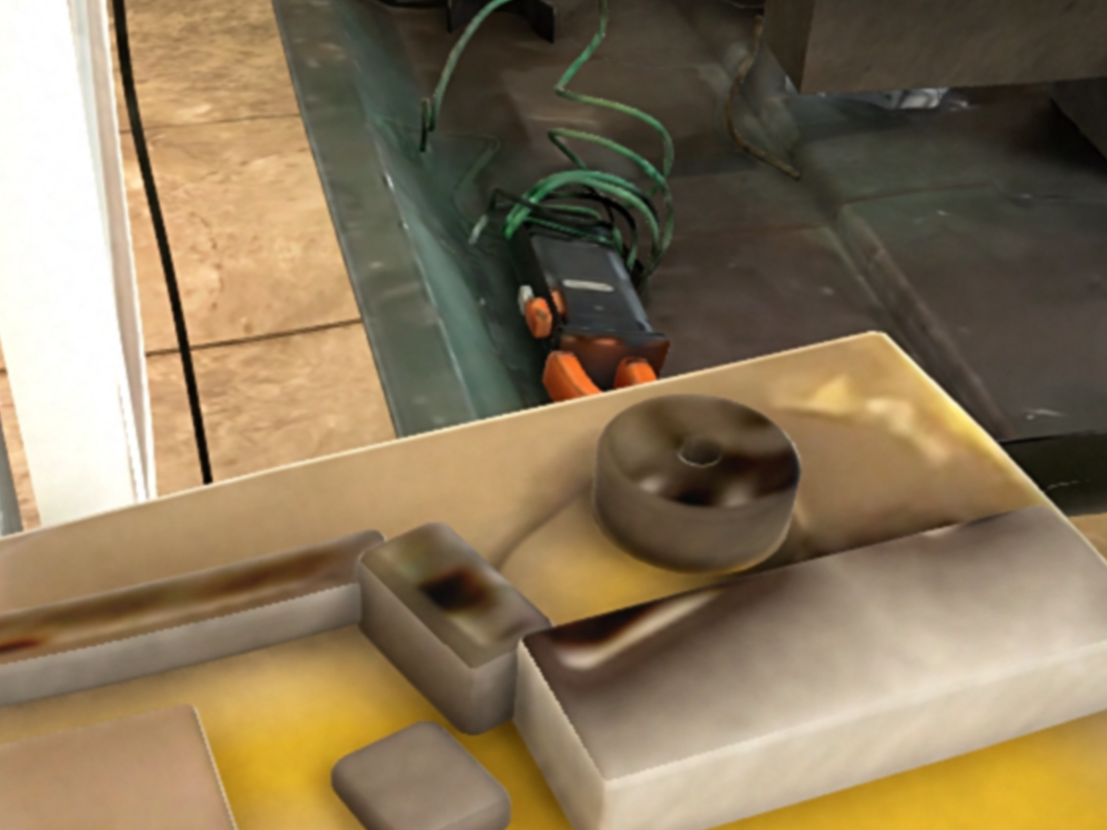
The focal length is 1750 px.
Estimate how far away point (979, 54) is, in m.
0.81
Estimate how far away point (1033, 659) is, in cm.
28.8
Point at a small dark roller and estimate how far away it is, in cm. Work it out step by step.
Position in the image: (737, 507)
Opposite edges: (593, 473), (795, 495)
Apparent size = √((795 - 593)² + (495 - 473)²) = 203 px
Actual size ≈ 3.8 cm
Depth = focal length × actual size / apparent size = 1750 × 3.8 / 203 = 32.8 cm
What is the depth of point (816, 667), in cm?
28.4
